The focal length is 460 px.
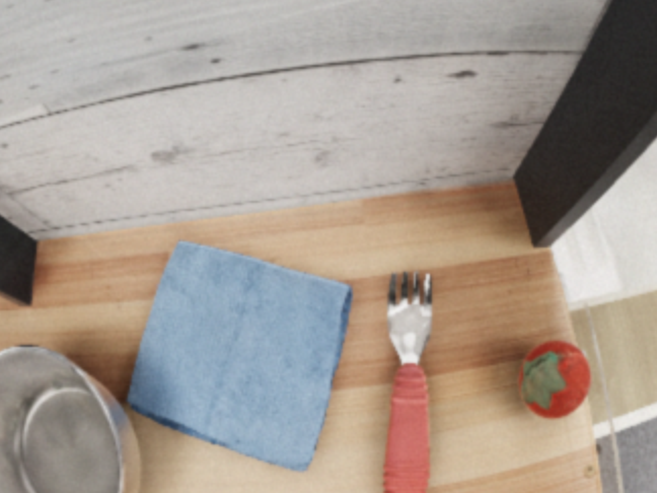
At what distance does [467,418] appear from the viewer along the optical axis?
0.228 m

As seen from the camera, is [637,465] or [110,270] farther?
[637,465]

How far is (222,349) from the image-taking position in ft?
0.788

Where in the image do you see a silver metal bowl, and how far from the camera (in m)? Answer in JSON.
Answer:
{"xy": [41, 435], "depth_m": 0.229}

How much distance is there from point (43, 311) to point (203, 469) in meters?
0.146

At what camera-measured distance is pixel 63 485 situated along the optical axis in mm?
218

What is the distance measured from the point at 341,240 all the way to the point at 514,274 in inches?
4.13

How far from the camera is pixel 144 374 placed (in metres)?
0.236

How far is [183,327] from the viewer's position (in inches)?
9.66

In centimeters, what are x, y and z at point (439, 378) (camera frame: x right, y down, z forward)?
(6.0, 7.2, 23.7)

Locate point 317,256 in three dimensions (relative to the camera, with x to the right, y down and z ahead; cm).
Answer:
(-0.6, 0.6, 26.5)

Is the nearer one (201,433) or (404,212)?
(201,433)

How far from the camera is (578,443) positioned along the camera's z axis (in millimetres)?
217

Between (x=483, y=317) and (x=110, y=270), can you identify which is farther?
(x=110, y=270)

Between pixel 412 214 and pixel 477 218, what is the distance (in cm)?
4.1

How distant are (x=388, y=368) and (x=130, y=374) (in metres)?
0.148

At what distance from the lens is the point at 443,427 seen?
227mm

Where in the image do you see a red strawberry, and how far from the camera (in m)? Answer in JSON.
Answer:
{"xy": [558, 388], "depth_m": 0.196}

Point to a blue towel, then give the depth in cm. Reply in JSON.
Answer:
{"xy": [278, 335], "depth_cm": 24.2}

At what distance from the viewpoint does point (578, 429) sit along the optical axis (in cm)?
22.0

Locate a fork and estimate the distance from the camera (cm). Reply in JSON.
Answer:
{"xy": [410, 378], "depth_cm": 22.5}
